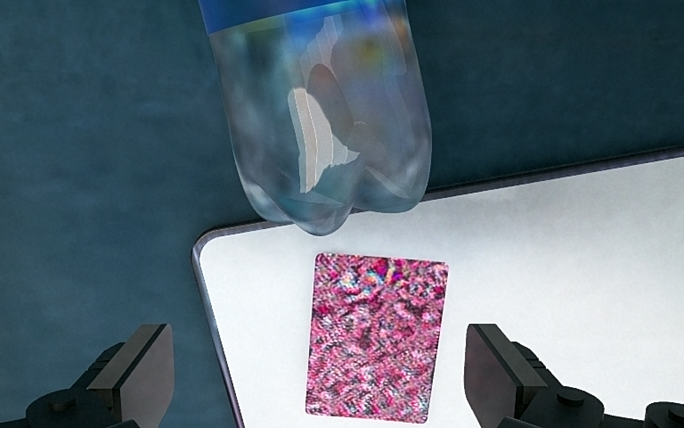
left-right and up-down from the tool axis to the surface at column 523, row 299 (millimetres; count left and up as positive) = (-88, -14)
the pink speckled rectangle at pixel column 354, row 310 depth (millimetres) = 230
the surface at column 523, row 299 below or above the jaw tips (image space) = above
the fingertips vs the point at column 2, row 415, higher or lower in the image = higher
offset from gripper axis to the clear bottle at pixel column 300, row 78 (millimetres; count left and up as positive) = (+5, +75)
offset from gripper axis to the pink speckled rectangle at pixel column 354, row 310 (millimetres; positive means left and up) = (-14, -18)
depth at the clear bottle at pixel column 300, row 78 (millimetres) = 146
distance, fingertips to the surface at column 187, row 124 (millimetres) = 110
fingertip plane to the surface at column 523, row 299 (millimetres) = 78
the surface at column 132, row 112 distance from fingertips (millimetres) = 124
